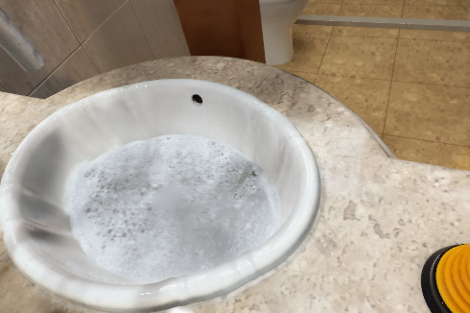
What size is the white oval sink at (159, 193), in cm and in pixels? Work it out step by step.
Real span ~ 41.9 cm
Endpoints: (0, 231), (315, 158)
Span in pixels = sqrt((315 - 0)**2 + (231 - 158)**2) = 323 px
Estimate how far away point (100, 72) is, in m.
1.268
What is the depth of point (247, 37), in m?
0.679
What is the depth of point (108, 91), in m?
0.553
